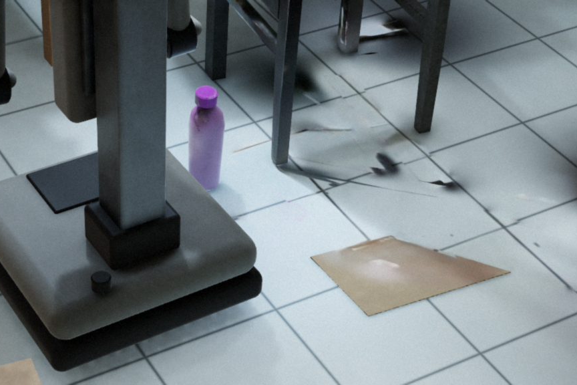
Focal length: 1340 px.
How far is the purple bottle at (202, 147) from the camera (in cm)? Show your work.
Actual span ≈ 8.1 cm
Endpoints: (188, 147), (223, 147)
Span in pixels = 223 - 188 = 35 px
Depth = focal length * actual span / span in pixels = 1340 * 8.1 / 35 = 310.1 cm
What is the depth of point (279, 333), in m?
2.84
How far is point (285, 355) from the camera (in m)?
2.79
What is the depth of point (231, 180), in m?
3.25
